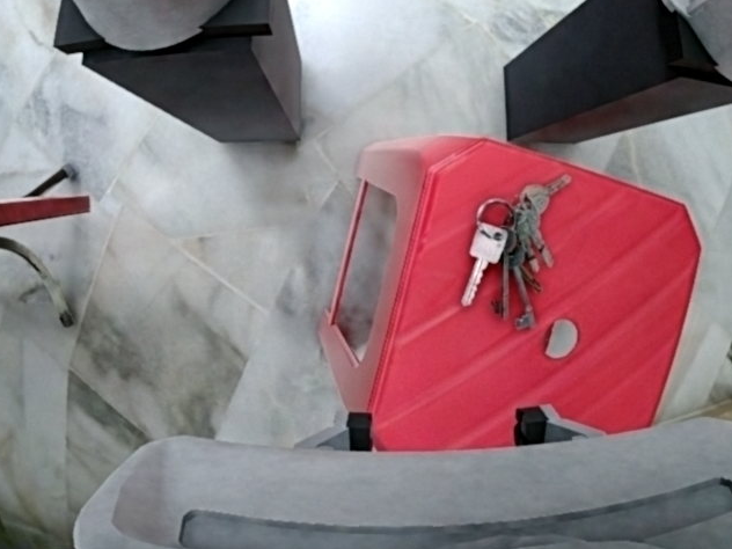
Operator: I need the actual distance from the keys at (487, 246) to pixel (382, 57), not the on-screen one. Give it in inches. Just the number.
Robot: 21.4
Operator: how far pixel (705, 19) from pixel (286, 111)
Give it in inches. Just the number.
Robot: 18.0
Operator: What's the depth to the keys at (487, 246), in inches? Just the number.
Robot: 12.3
